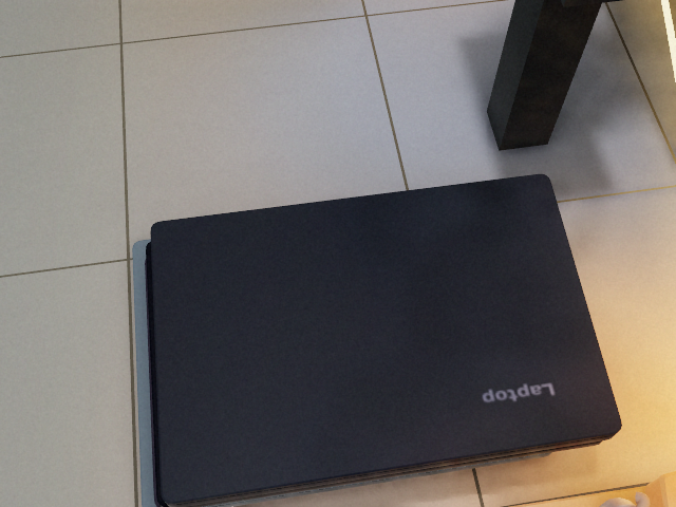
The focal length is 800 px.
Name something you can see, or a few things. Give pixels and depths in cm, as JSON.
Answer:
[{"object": "laptop", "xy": [318, 332], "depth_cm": 67.5}]

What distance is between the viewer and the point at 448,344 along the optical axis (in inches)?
26.35

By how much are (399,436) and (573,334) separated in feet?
0.57

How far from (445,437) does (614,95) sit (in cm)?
49.9

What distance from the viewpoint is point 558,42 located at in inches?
29.14

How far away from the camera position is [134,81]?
0.93 m

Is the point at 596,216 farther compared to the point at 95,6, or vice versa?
the point at 95,6

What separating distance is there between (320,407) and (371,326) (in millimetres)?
82

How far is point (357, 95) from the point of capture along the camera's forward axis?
3.025 feet

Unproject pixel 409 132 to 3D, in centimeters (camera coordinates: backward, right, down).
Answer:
(-89.6, 8.0, -13.6)

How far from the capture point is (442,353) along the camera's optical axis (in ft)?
2.18

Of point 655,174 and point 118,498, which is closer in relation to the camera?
point 118,498

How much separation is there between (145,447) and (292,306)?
7.09 inches

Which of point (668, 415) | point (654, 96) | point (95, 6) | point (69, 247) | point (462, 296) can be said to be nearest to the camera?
point (462, 296)

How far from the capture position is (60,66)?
37.13 inches

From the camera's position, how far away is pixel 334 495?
70.3 cm

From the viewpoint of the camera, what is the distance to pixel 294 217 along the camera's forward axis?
0.73 m

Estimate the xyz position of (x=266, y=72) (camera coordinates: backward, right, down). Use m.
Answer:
(-0.939, -0.084, -0.214)
